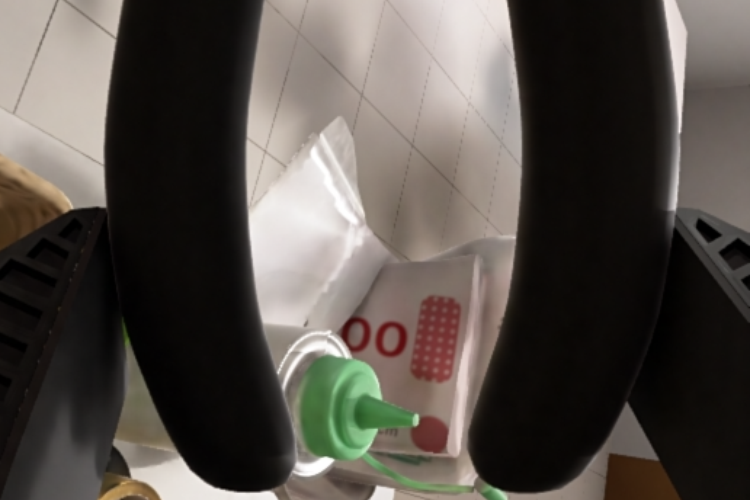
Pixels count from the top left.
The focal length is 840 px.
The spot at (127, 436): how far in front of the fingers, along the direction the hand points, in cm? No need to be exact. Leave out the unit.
23
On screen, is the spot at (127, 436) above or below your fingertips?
below
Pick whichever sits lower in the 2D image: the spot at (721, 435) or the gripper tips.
the spot at (721, 435)
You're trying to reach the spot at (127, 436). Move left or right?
left
